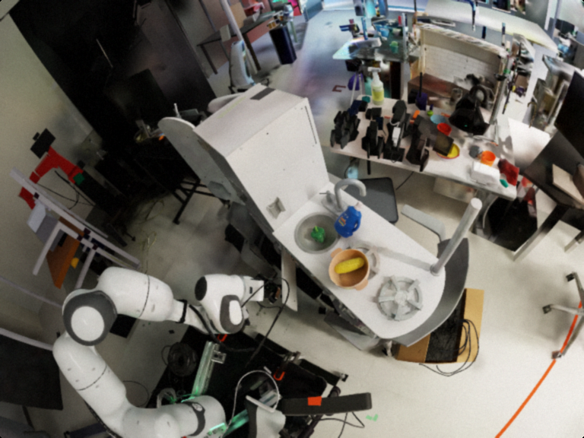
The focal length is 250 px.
Prompt: Find the distance between the point at (124, 326) and the camera. Answer in cm. Round it.
Response: 177

Prompt: How far away from the viewer does the point at (233, 367) sit? Answer in cm. Round it.
Response: 79

Prompt: Between the orange bowl located at (337, 255) and the point at (236, 188), which is further from where the shot was taken?
Response: point at (236, 188)

